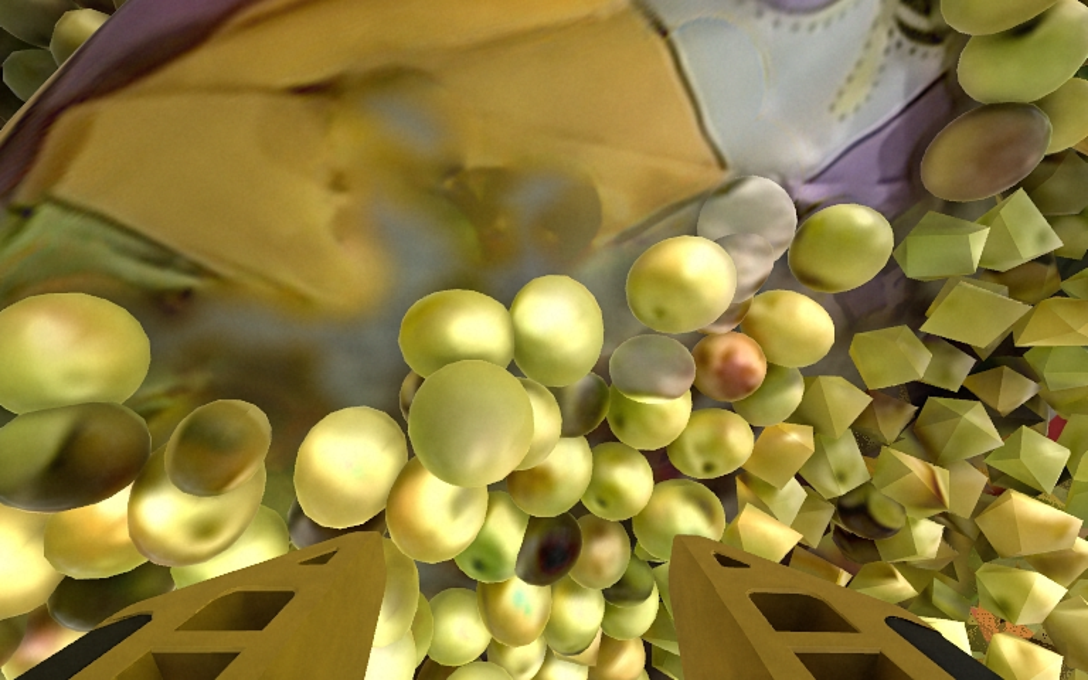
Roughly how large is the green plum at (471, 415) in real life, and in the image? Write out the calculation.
Physical size ≈ 3.9 cm
Opposite edges: (471, 359), (471, 486)
Apparent size = 486 − 359 = 127 px
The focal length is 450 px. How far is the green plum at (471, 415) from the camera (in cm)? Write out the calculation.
Depth = focal length × physical size / apparent size = 450 × 3.9 / 127 = 13.8 cm
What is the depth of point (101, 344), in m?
0.125
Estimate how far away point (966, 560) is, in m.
0.312
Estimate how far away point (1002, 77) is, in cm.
18.8
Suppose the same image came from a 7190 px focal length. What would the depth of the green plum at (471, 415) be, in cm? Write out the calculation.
Depth = focal length × physical size / apparent size = 7190 × 3.9 / 127 = 220.8 cm
